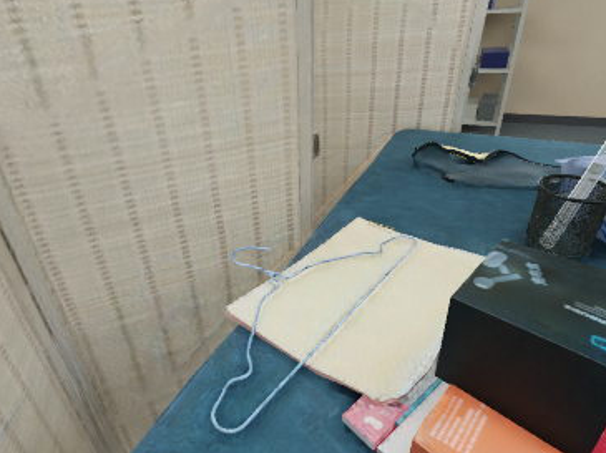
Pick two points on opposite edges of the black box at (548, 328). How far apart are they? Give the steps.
True size ≈ 13.1 cm
Endpoints: (498, 413), (587, 264)
Apparent size = √((587 − 498)² + (413 − 264)²) = 174 px
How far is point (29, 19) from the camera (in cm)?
45.3
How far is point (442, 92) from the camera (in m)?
1.062
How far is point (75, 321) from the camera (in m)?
0.657
